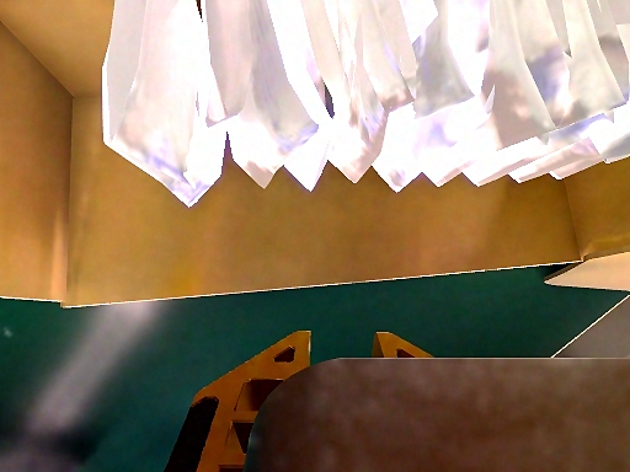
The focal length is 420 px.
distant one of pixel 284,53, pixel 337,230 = pixel 337,230
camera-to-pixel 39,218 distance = 175 millimetres
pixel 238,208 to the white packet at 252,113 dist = 65 millimetres
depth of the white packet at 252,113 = 151 millimetres
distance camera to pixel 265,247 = 203 millimetres
